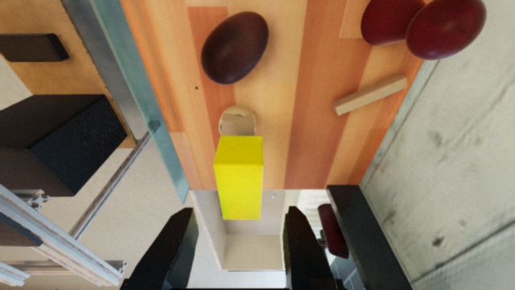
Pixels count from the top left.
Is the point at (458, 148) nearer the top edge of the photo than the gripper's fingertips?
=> yes
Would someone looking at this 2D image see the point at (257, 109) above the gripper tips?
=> yes
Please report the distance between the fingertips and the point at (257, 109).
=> 11.4 centimeters
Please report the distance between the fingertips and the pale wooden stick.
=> 14.9 centimeters
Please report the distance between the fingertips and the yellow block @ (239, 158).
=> 3.6 centimeters
